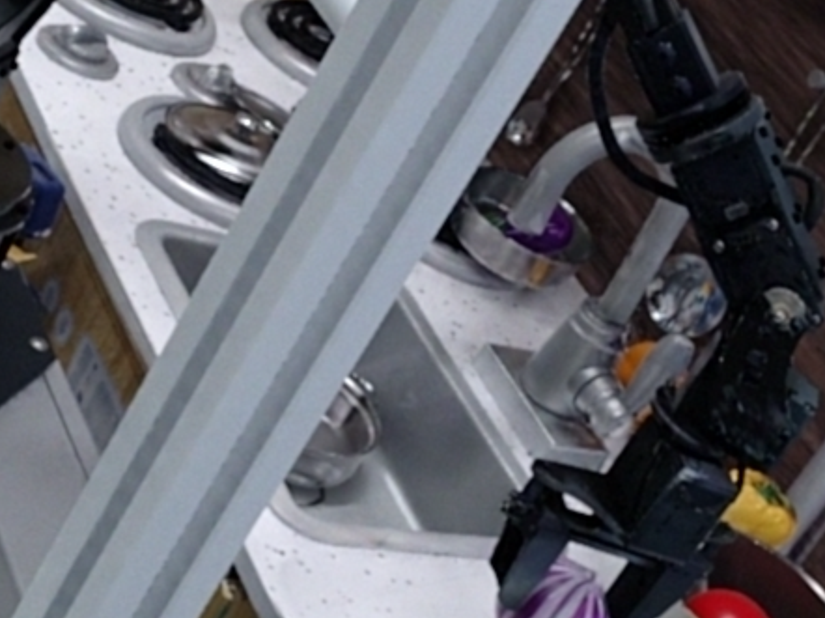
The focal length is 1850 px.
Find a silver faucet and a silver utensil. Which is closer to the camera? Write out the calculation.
Silver faucet: pixel (555, 417), depth: about 102.2 cm
Silver utensil: pixel (525, 124), depth: about 128.5 cm
Compare the depths: 102.2 < 128.5
Closer to the camera: silver faucet
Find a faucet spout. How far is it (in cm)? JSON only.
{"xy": [529, 202], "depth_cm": 94.2}
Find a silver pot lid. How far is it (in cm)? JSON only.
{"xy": [236, 139], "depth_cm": 106.0}
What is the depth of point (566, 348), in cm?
101.2
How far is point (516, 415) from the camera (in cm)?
102.2
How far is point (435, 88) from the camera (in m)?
0.385
